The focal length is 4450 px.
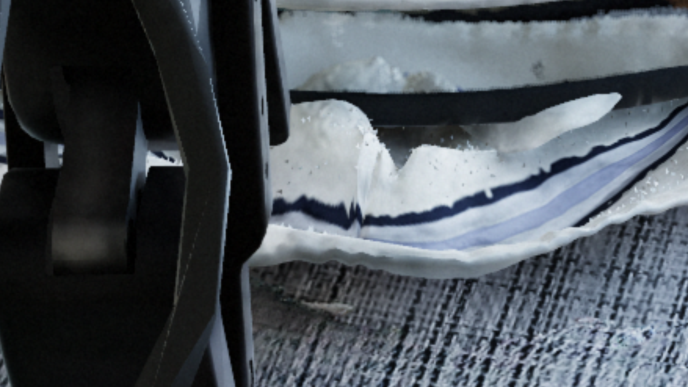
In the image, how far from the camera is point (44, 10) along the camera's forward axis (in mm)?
558

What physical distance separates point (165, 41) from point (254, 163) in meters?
0.09

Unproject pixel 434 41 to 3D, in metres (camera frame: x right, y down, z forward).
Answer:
(0.017, -0.028, 0.833)

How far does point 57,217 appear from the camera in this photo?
21.75 inches

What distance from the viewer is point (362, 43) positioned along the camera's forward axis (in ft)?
2.74

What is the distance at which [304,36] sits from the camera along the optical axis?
0.84m

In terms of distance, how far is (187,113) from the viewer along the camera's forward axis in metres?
0.50

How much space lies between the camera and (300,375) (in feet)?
2.74

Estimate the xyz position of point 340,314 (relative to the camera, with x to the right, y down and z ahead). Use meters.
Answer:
(-0.001, 0.023, 0.845)

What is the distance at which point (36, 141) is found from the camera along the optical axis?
0.59 meters

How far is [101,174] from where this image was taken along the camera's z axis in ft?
1.83

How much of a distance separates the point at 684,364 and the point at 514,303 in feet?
0.12

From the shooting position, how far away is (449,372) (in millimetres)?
834

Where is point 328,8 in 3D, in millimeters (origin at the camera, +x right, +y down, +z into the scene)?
(-3, -35, 832)
